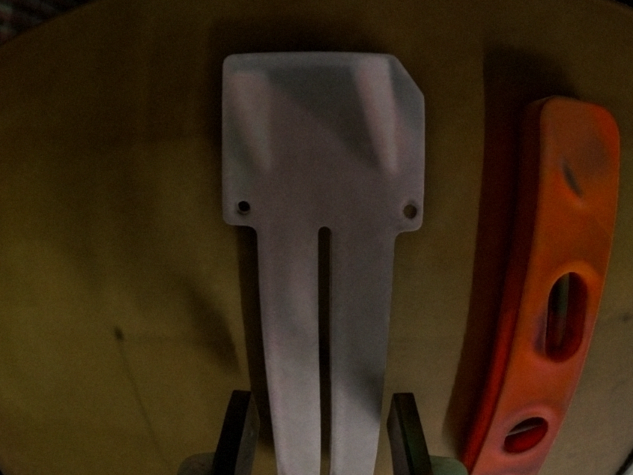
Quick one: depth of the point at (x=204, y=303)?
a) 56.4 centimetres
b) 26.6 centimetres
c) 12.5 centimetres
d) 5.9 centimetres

c

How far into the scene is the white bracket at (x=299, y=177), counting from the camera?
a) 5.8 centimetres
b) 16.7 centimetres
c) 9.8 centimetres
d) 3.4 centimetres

c

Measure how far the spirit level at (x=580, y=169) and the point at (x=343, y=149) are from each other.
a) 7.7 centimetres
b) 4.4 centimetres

a

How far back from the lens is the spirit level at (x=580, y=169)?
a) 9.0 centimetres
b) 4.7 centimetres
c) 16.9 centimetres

a

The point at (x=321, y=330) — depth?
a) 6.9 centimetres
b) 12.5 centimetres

b

